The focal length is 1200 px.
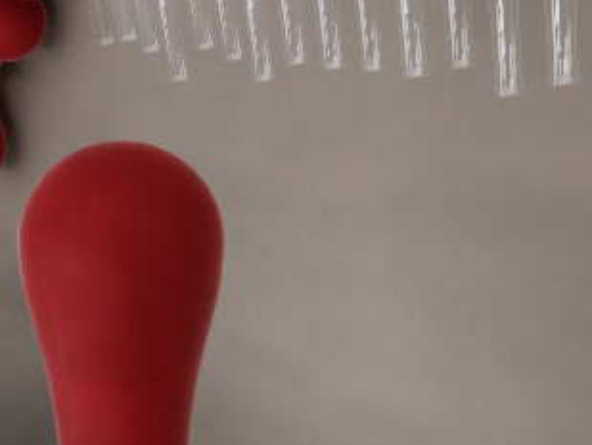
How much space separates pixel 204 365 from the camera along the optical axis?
21.6 centimetres

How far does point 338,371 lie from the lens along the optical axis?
0.190 metres

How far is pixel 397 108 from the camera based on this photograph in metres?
0.169

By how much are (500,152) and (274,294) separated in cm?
5.3

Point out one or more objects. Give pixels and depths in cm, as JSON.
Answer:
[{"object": "dropper", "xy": [154, 242], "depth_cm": 8.2}]

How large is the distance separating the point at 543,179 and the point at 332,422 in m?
0.060

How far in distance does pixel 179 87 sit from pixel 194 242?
123 millimetres

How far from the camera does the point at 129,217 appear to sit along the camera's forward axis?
3.23 inches

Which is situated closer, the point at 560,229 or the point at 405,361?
the point at 560,229

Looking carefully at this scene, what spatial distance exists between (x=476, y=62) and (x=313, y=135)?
1.30 inches

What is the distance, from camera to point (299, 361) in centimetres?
19.6

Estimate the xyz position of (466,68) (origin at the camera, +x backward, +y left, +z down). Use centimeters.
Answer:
(-15.9, -2.2, -2.0)

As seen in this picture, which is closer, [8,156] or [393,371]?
[393,371]

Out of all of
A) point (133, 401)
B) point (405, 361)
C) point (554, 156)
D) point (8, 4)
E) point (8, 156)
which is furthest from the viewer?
point (8, 156)

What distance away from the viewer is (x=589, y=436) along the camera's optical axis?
0.515 ft

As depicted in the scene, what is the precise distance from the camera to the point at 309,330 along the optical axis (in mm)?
193

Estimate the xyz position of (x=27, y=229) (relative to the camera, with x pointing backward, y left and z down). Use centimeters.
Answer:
(-8.5, 1.9, 0.0)

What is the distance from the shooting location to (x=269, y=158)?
0.191 m
